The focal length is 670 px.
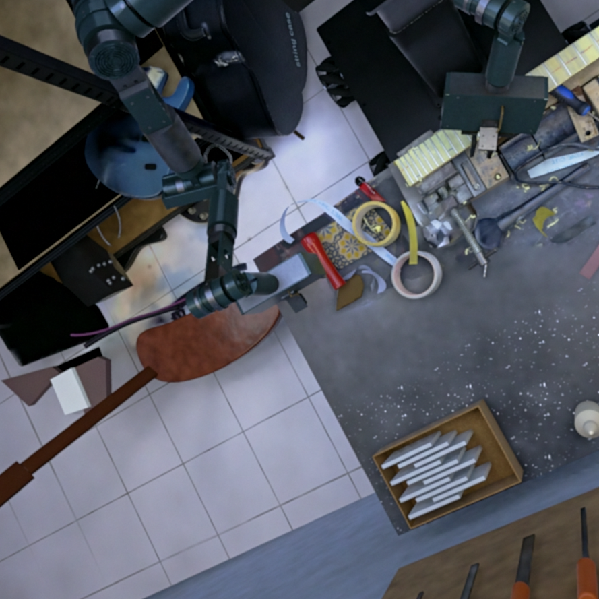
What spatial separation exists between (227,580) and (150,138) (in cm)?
152.6

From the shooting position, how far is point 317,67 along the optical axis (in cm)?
211.7

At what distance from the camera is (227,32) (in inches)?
70.11

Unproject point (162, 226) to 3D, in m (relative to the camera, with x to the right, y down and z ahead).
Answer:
(-0.513, -0.273, 2.526)

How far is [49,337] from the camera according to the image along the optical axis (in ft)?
8.38

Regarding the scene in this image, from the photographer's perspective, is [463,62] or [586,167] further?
[463,62]

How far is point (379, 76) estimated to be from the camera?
192.1cm

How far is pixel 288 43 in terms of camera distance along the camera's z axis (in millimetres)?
2142

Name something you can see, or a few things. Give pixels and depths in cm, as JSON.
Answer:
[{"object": "white tape roll", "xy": [397, 282], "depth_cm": 133.0}, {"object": "screwdriver", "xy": [566, 96], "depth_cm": 116.4}]

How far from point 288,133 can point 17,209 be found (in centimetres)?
92.1

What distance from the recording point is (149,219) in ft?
7.96

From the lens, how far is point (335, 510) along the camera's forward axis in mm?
2325

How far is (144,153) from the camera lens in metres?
1.98

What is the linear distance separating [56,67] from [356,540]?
1323 millimetres

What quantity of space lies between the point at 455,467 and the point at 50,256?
5.068 feet

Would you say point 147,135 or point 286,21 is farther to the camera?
point 286,21

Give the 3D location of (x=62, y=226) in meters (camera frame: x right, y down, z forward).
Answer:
(-0.752, -0.231, 2.151)

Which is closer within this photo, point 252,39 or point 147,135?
point 147,135
